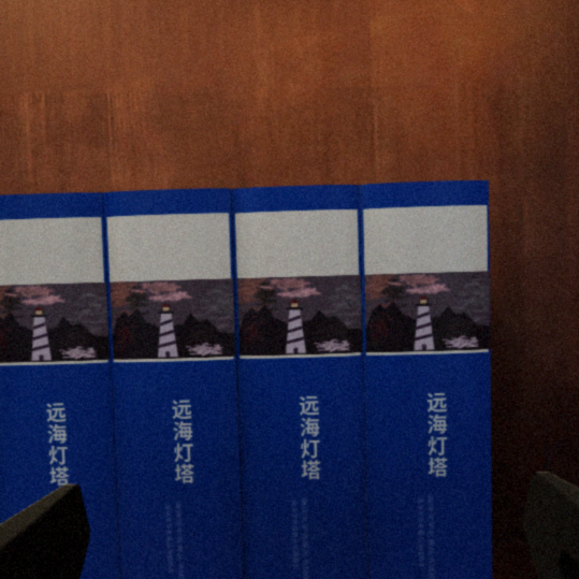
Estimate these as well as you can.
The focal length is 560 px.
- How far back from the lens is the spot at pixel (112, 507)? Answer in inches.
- That's 8.6 inches.
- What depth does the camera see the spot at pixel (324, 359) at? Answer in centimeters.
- The camera is 21.6 centimeters from the spot at pixel (324, 359).
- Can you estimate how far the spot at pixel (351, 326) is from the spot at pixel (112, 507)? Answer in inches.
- They're about 4.7 inches apart.
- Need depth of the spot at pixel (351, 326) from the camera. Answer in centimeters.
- 21.6 centimeters.
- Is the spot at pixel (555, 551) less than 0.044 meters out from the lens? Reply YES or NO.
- NO
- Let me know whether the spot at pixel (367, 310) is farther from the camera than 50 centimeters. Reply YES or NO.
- NO
